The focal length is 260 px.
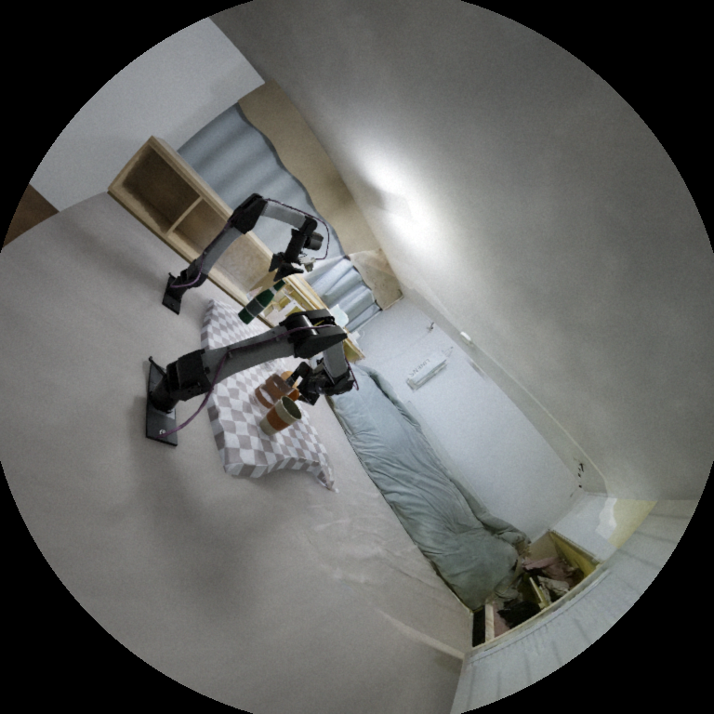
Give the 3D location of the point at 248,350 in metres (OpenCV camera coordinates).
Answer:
(-0.220, -0.012, 0.490)

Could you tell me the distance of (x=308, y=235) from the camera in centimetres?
91.0

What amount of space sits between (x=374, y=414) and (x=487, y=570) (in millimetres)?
1190

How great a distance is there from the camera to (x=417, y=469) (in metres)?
1.386

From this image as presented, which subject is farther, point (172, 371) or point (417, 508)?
point (417, 508)

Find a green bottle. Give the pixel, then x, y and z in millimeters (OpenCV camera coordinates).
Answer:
(258,302), at (-435, -241, 1062)

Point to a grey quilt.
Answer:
(456, 545)

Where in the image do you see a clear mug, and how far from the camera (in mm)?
(258,398), 701 mm

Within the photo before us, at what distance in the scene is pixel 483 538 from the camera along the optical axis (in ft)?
3.515

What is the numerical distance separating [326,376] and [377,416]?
895 mm

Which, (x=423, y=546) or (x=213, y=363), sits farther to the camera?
(x=423, y=546)

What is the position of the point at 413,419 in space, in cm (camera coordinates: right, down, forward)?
(40.0, 44.6, 175.5)

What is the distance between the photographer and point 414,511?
1164 mm

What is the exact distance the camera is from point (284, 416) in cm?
64.7

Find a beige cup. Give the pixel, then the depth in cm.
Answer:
(287, 414), 64.5 cm

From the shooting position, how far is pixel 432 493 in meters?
1.281

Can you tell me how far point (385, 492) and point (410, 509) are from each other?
6.70 inches

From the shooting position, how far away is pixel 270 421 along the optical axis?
65.6 cm

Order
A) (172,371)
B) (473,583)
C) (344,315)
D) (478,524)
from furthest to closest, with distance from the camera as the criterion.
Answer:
(344,315) → (478,524) → (473,583) → (172,371)

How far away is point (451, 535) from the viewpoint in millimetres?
1067

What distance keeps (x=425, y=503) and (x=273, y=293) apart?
132.5cm
